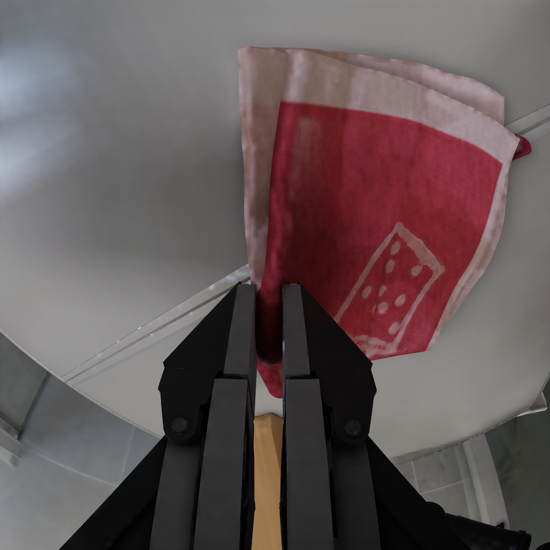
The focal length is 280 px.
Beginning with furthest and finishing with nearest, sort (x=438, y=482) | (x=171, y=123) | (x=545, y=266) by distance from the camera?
(x=438, y=482) > (x=545, y=266) > (x=171, y=123)

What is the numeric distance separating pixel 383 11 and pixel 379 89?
47 millimetres

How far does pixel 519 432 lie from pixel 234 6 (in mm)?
1112

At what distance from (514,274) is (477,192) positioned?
0.353 feet

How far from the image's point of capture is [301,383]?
0.062 m

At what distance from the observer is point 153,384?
0.250m

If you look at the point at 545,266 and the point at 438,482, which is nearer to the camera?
the point at 545,266

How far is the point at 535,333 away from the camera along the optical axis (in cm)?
20.6

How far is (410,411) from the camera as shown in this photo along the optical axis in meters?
0.288

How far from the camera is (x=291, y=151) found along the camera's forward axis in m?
0.085

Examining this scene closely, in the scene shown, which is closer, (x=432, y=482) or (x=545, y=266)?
(x=545, y=266)

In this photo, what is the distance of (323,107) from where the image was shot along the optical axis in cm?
8.0

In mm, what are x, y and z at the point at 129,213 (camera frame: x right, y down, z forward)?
(-81, -34, 137)

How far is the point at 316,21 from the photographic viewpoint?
0.081 m

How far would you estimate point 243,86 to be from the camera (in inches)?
2.63

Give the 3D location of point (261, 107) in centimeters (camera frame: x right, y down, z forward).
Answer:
(-0.4, -5.0, 7.3)

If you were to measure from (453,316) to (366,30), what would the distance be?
0.200 metres
